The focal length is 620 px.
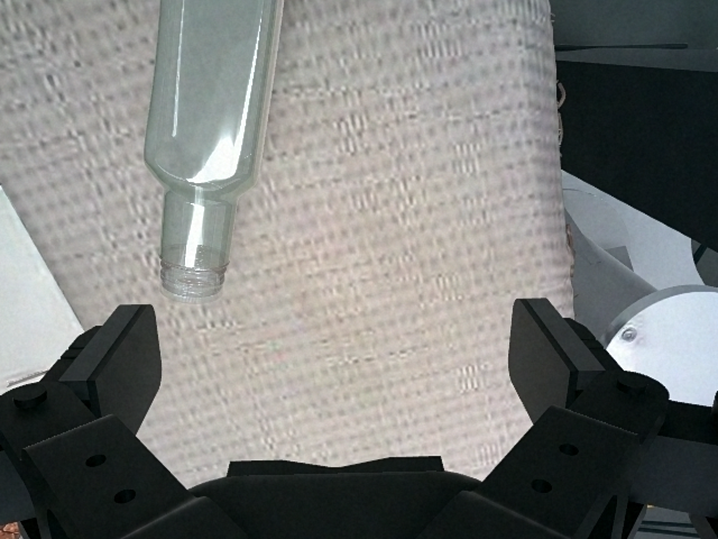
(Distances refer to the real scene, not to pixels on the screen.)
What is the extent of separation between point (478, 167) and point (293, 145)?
0.114 meters

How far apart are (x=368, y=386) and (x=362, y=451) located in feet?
0.177

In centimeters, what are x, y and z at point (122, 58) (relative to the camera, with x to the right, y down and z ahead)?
(-13.3, -11.8, 34.7)

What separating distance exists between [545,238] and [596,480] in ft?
1.111

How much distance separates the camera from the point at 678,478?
102mm

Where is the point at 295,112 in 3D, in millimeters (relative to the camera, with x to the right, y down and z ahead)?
(-37, -92, 362)

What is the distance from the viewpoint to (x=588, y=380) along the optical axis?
0.113m

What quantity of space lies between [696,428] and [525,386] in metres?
0.041

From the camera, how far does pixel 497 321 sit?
416mm

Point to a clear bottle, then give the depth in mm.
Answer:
(226, 96), 298 mm

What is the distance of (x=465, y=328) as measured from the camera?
41.6 centimetres

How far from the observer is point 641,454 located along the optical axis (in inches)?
3.61

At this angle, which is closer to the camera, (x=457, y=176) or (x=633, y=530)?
(x=633, y=530)

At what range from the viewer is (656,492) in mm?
104

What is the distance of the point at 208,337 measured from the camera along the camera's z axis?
0.409 metres

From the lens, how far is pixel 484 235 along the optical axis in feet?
1.294

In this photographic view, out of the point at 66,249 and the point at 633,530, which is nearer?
the point at 633,530

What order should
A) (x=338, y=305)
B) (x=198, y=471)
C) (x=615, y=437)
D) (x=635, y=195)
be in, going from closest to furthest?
(x=615, y=437), (x=338, y=305), (x=198, y=471), (x=635, y=195)
